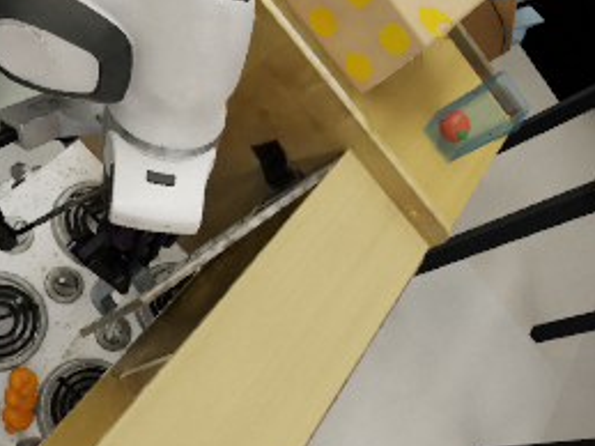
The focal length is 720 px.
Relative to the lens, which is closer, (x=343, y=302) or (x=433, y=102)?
(x=343, y=302)

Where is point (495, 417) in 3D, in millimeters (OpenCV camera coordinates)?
(640, 629, 2277)

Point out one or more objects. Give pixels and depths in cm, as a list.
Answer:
- clear container [451, 134]: 86.6 cm
- orange bread [21, 414]: 92.5 cm

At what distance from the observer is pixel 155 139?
51.7 centimetres

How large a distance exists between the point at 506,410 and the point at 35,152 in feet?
5.334

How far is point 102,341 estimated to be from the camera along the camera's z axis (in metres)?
1.031

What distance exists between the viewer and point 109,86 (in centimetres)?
47.9

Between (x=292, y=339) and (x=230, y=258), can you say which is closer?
(x=292, y=339)

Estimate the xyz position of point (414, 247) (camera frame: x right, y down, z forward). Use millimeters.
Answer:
(139, 29, 849)

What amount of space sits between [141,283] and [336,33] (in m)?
0.345

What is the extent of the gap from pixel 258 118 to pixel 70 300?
383 mm

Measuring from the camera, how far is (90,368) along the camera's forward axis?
0.996m

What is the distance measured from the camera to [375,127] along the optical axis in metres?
0.841

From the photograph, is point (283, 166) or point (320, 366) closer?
point (320, 366)

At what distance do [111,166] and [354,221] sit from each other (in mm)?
344

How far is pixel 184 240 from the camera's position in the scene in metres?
1.136

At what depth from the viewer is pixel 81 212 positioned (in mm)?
1070

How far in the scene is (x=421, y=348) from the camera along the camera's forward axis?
2.181 metres
